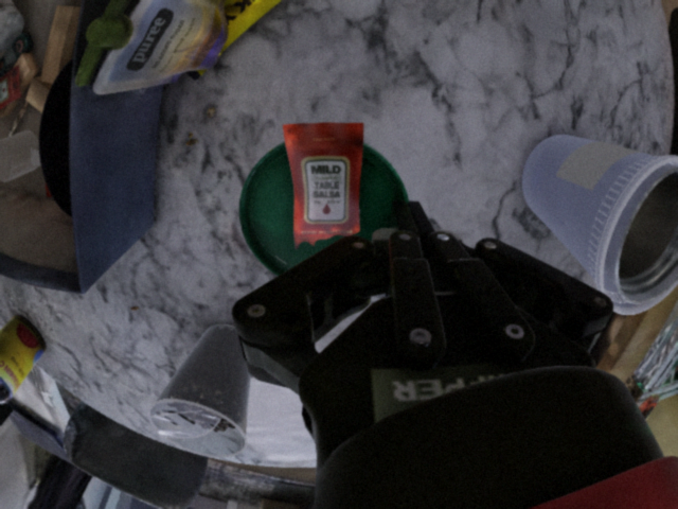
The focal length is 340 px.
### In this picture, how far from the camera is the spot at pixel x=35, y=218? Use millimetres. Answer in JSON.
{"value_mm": 245}

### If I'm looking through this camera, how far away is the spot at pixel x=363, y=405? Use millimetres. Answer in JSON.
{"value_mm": 68}

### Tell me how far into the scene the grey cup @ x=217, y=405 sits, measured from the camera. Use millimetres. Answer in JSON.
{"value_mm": 250}

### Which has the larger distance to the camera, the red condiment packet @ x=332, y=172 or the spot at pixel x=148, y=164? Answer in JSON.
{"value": "spot at pixel x=148, y=164"}

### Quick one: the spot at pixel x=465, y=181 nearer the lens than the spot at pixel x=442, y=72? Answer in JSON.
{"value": false}

